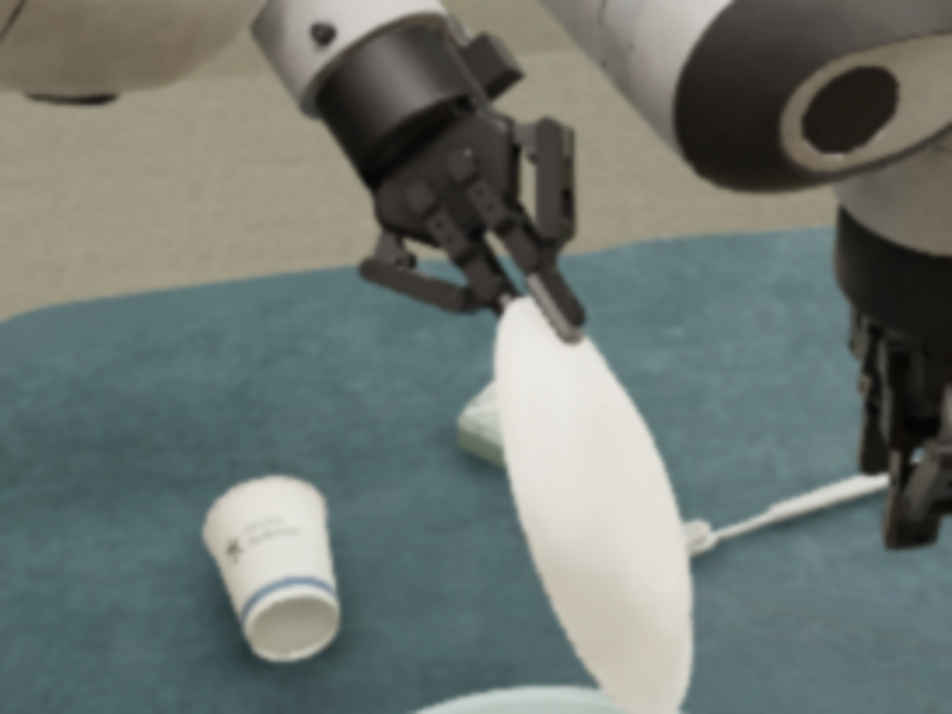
What would a ruler say the white paper cup at pixel (281,579) is, lengthwise? A rough figure will do.
-> 4 inches.
Determine the distance from the white round plate at pixel (582,495) to the white paper cup at pixel (281,579).
A. 12 inches
B. 6 inches
-> A. 12 inches
Wider than 4 inches? I mean the white paper cup at pixel (281,579).
A. No
B. Yes
-> A. No
